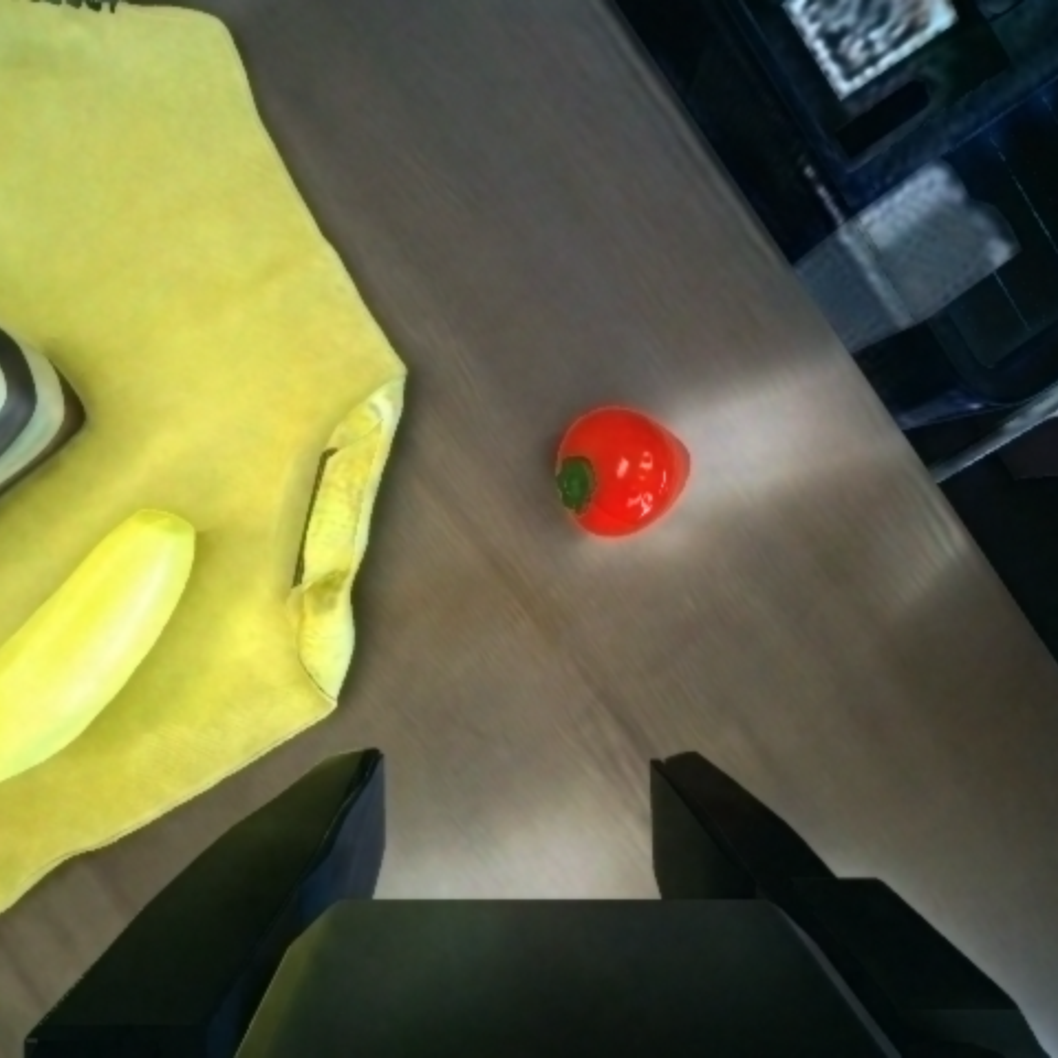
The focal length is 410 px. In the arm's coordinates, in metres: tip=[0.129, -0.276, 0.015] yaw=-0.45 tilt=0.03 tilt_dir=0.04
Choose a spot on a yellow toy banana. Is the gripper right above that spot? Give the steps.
Yellow toy banana: at (109, 629)
Spot straight below the gripper: (501, 675)
Gap right in the image ≈ -0.116 m
Gap up in the image ≈ 0.025 m
Image right, in the arm's axes = (cos(yaw), sin(yaw)) = (cos(-0.45), sin(-0.45)) = (0.900, -0.435)
Image up, in the arm's axes = (-sin(yaw), cos(yaw)) = (0.435, 0.900)
Move = gap right * image right + gap up * image up = -0.116 * (0.900, -0.435) + 0.025 * (0.435, 0.900) = (-0.094, 0.073) m
New position = tip + move = (0.129, -0.276) + (-0.094, 0.073) = (0.035, -0.203) m
Length of the move = sqrt((-0.094)^2 + 0.073^2) = 0.119 m
Lined up (within 0.02 m)? 0.119 >= 0.02, so no
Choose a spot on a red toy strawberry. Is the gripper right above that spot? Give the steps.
Red toy strawberry: at (631, 468)
Spot straight below the gripper: (501, 675)
Gap right in the image ≈ 0.035 m
Gap up in the image ≈ 0.071 m
Image right, in the arm's axes = (cos(yaw), sin(yaw)) = (cos(-0.45), sin(-0.45)) = (0.900, -0.435)
Image up, in the arm's axes = (-sin(yaw), cos(yaw)) = (0.435, 0.900)
Move = gap right * image right + gap up * image up = 0.035 * (0.900, -0.435) + 0.071 * (0.435, 0.900) = (0.062, 0.049) m
New position = tip + move = (0.129, -0.276) + (0.062, 0.049) = (0.191, -0.227) m
Length of the move = sqrt(0.062^2 + 0.049^2) = 0.079 m
Lined up (within 0.02 m)? 0.079 >= 0.02, so no
